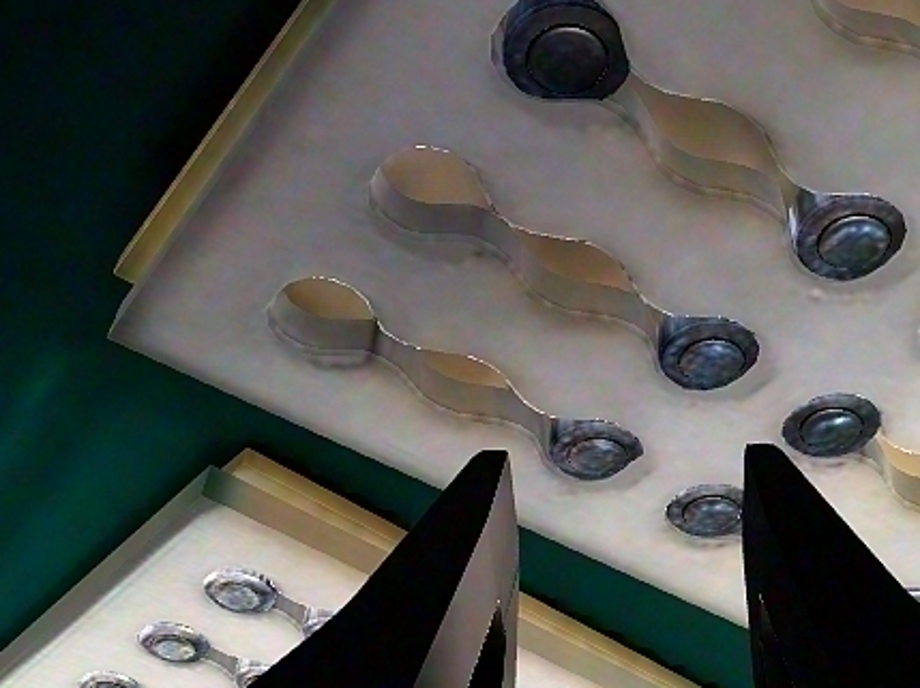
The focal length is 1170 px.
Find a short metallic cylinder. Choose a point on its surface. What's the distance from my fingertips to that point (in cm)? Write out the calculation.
Where the fingertips would meet: at (628, 495), depth ≈ 11.6 cm
Short metallic cylinder: at (695, 361), depth ≈ 13.7 cm
Ahead = object depth − fingertip depth = 13.7 − 11.6 = 2.1 cm
Right of the fingertips ≈ 0.9 cm
Down from the fingertips ≈ -1.1 cm
Total distance = √(ahead² + right² + down²) = √(2.1² + 0.9² + (-1.1)²) = 2.5 cm
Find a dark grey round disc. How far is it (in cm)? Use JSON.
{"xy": [848, 251], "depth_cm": 12.5}
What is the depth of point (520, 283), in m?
0.13
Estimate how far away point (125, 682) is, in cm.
21.6
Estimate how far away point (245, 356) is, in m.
0.14
